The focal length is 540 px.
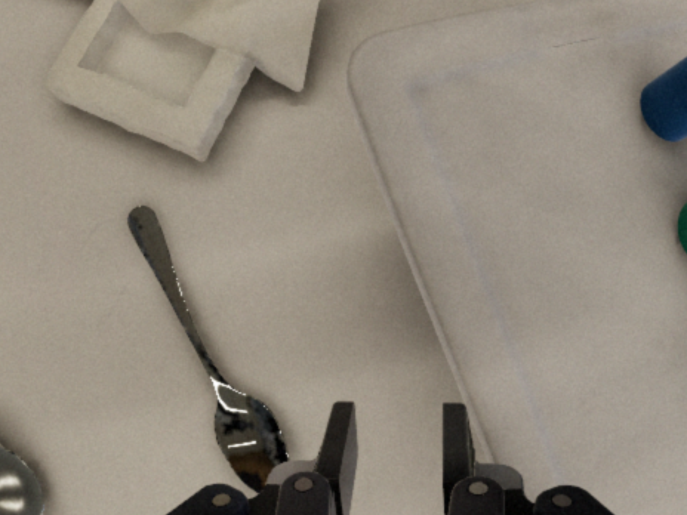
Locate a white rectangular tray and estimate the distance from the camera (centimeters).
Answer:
(99, 59), 29.6 centimeters

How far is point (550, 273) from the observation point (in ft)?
0.629

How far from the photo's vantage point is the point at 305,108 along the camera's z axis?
1.032 feet

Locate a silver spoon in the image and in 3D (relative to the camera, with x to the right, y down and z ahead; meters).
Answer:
(252, 459), at (-0.053, 0.111, 0.282)

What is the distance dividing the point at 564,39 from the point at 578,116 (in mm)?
36

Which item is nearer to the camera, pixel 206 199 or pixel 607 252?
pixel 607 252

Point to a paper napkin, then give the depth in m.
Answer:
(249, 9), 0.283 m

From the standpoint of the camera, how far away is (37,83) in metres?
0.304

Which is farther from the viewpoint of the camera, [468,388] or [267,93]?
[267,93]

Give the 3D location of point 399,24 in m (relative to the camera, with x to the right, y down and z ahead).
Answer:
(0.033, -0.151, 0.325)

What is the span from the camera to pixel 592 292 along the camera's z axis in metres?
0.192

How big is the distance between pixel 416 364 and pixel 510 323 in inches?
4.79

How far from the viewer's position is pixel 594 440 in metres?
0.185

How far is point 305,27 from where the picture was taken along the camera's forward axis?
0.292 metres

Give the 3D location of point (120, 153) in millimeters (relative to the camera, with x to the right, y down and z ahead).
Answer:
(-136, -61, 304)

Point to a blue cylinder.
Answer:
(684, 108)

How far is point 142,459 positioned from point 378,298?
0.552 ft

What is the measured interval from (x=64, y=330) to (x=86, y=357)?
2.1 cm

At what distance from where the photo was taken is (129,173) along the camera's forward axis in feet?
0.993

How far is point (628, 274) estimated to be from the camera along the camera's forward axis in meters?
0.193
